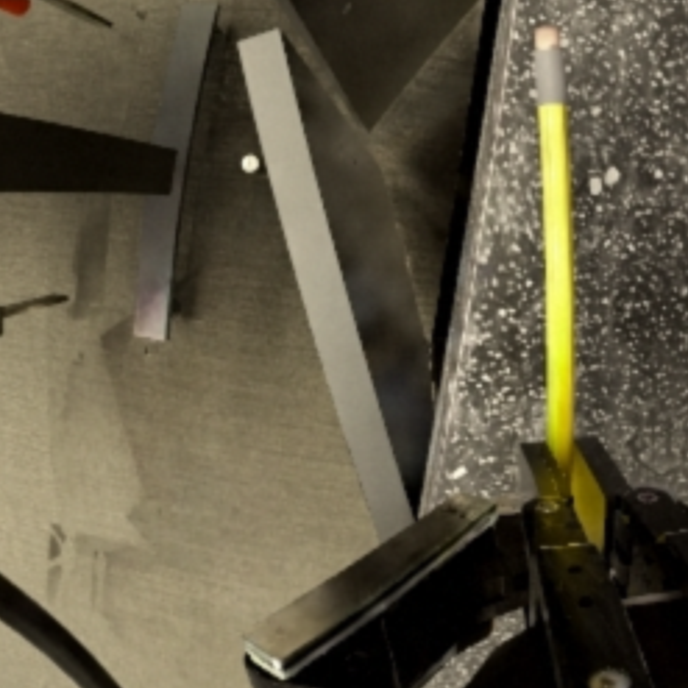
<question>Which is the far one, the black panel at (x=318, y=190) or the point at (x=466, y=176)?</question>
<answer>the point at (x=466, y=176)</answer>
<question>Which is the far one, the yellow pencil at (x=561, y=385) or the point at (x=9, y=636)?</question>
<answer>the point at (x=9, y=636)</answer>
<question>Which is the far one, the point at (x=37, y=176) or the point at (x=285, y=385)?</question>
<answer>the point at (x=285, y=385)</answer>
